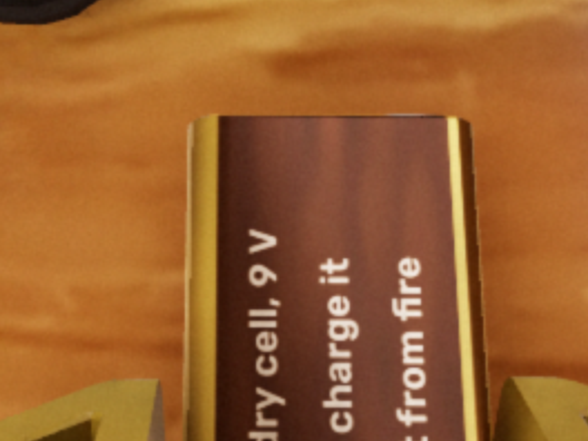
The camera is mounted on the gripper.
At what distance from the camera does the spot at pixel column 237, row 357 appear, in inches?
3.5 in.
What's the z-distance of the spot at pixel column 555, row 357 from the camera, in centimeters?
12.4 cm.
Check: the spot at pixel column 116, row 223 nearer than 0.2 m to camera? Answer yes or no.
Yes.
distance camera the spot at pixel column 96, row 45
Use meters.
0.132 m.
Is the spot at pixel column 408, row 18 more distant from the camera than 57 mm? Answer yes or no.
Yes.
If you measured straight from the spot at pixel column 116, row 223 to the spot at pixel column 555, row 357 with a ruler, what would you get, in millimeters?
51 mm.
